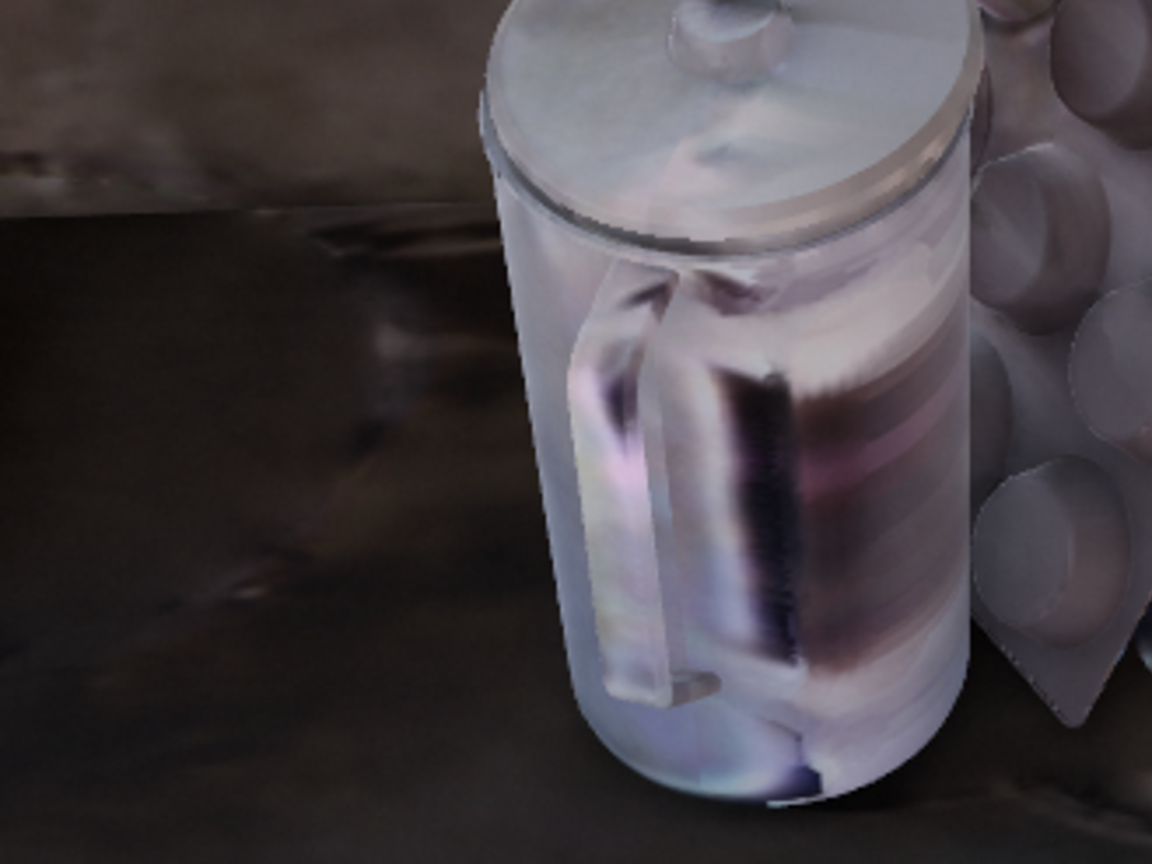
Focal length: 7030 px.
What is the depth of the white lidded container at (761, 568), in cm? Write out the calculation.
Real size ≈ 14.3 cm
Edge pixels: (536, 443), (969, 446)
Size in the image = √((969 − 536)² + (446 − 443)²) = 433 px
Distance = focal length × real size / size in the image = 7030 × 14.3 / 433 = 232.2 cm
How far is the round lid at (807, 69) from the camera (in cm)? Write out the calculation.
Real size ≈ 15.8 cm
Edge pixels: (486, 69), (983, 69)
Size in the image = 983 − 486 = 497 px
Distance = focal length × real size / size in the image = 7030 × 15.8 / 497 = 223.5 cm
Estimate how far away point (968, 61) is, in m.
2.208
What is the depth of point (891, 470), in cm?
227.2
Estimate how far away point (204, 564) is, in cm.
246.9
